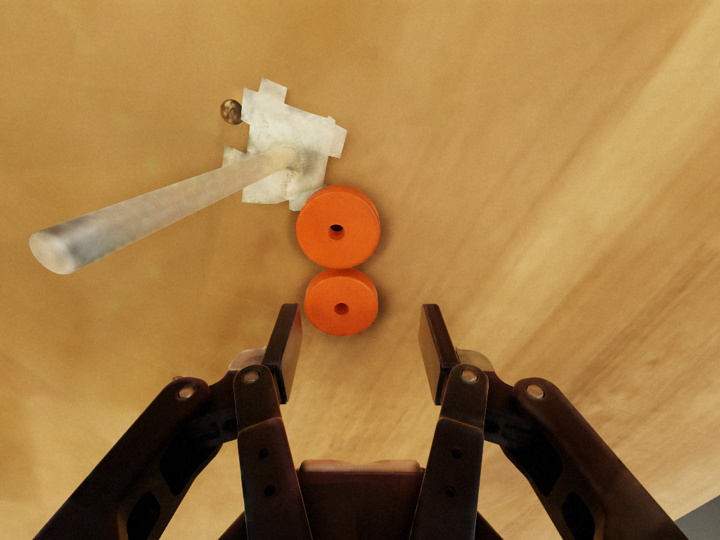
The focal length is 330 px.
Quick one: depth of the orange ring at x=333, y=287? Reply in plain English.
It's roughly 158 millimetres from the lens.
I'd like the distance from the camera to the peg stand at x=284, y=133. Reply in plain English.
It's about 130 millimetres away.
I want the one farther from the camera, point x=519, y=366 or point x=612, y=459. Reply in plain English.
Point x=519, y=366 is more distant.
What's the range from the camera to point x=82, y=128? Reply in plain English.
131 millimetres, roughly.
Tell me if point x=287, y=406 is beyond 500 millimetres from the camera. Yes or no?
no
